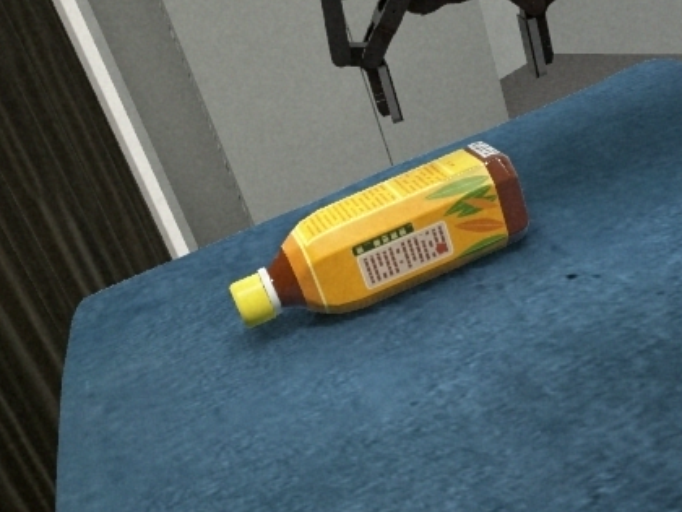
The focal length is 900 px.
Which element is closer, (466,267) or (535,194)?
(466,267)

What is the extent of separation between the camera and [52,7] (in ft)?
3.33

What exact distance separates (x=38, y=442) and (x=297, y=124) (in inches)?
57.13

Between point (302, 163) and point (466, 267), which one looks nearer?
point (466, 267)

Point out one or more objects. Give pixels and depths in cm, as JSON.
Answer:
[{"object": "yellow drink bottle", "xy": [353, 269], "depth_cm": 59.0}]

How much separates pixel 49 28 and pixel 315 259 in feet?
1.92

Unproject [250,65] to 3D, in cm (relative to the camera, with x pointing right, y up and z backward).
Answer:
(-21.7, 45.7, -218.5)

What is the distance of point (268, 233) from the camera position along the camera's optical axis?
79.1 centimetres

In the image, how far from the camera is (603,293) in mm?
540

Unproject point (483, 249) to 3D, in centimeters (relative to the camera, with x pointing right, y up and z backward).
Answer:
(9.6, 0.4, -61.2)

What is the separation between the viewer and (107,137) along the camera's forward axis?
1077 mm

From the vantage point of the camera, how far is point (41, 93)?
0.99 m

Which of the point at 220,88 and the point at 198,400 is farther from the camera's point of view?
the point at 220,88

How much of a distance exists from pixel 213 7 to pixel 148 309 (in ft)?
4.95

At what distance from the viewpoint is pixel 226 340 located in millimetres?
642

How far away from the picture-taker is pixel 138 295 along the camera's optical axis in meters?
0.77

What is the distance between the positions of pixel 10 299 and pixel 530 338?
24.16 inches

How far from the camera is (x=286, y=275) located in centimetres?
59.6
